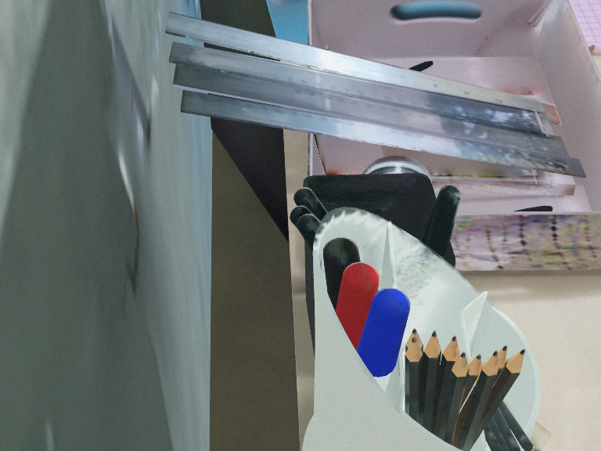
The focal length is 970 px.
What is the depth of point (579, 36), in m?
0.787
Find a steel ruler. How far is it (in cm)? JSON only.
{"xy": [209, 35], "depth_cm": 74.5}
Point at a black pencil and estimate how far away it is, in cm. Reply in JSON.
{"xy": [429, 353], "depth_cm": 37.9}
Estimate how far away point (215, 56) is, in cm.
73.0
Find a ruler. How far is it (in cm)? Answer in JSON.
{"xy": [293, 77], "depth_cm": 73.6}
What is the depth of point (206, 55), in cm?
72.8
